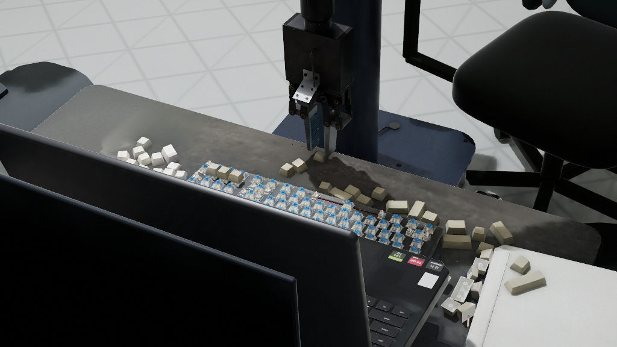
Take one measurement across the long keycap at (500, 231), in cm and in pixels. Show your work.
Physical span ≈ 3.8 cm
Endpoints: (493, 222), (510, 244)
Span in the image = √((510 - 493)² + (244 - 222)²) = 28 px
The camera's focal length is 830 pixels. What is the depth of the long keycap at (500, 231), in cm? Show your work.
Depth = focal length × physical span / span in the image = 830 × 3.8 / 28 = 112.6 cm
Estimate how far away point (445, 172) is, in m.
1.93
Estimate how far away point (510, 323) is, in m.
1.02
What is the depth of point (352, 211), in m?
1.18
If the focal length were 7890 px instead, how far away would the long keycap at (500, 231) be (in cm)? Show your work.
Depth = focal length × physical span / span in the image = 7890 × 3.8 / 28 = 1070.8 cm
